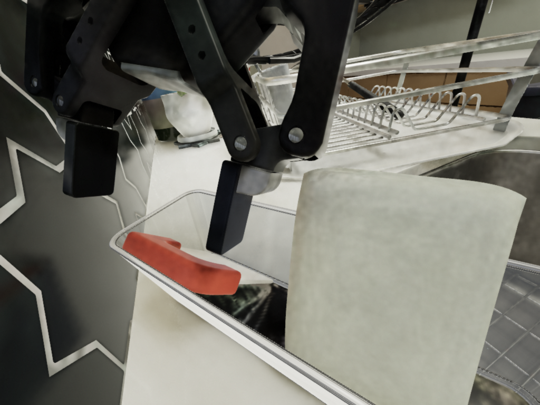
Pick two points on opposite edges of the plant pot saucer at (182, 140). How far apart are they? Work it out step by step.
Real span: about 10.5 cm
Edges: (177, 140), (217, 131)
Span in the image = sqrt((217 - 177)^2 + (140 - 131)^2) = 41 px
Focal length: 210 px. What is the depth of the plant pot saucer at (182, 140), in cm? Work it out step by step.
Depth = focal length * real span / span in the image = 210 * 10.5 / 41 = 53.8 cm
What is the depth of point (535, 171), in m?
0.325
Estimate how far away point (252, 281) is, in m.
0.137
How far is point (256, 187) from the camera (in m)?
0.079
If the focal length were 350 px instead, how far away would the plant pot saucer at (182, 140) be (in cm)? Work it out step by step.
Depth = focal length * real span / span in the image = 350 * 10.5 / 41 = 89.6 cm
